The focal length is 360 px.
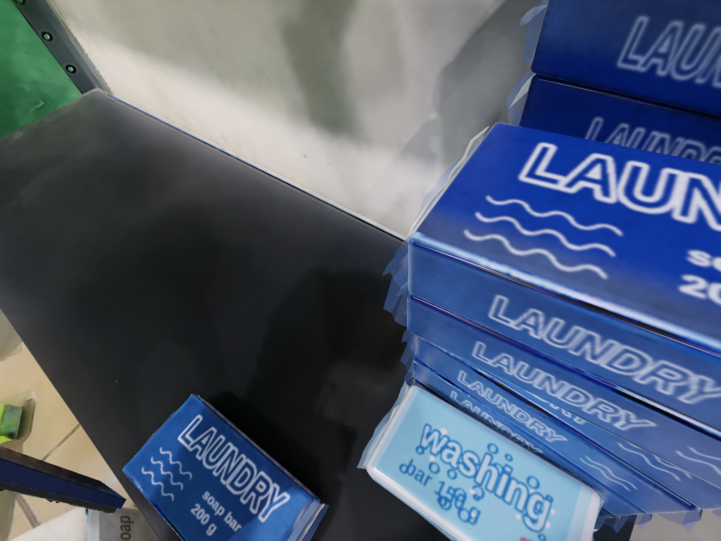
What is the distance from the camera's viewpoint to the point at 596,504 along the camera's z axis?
0.157 meters

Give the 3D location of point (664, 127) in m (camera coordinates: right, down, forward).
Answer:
(0.098, -0.046, 0.116)

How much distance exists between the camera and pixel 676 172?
0.319ft

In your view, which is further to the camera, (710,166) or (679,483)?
(679,483)

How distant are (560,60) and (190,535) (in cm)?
29.7

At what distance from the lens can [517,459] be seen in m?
0.170

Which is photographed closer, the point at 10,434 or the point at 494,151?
the point at 494,151

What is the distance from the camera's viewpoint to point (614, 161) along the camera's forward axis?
0.338ft

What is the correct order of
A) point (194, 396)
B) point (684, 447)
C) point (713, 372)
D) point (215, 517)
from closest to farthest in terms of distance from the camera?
1. point (713, 372)
2. point (684, 447)
3. point (215, 517)
4. point (194, 396)

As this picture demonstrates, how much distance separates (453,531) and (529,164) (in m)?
0.155

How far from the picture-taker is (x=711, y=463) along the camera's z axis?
9.5 cm

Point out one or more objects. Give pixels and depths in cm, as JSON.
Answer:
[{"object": "light blue pack", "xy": [450, 472], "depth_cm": 17.0}]

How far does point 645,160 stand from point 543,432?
11.6cm

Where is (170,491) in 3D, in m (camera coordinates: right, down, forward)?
(-0.121, 0.140, 0.228)

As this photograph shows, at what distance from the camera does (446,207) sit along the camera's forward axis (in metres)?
0.101

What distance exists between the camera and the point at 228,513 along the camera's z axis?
0.217 meters

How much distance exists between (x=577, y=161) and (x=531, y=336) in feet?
0.174

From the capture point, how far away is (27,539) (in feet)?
0.752
